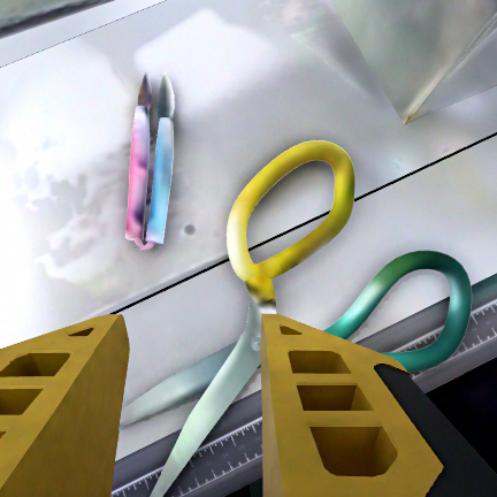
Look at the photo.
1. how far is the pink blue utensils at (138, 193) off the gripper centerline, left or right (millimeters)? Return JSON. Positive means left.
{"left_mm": 46}
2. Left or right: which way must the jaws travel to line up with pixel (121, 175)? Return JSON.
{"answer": "left"}
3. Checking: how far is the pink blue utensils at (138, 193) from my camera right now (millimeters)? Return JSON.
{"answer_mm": 229}
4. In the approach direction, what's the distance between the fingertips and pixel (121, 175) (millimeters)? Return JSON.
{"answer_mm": 152}
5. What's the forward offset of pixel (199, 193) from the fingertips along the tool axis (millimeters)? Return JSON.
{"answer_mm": 143}
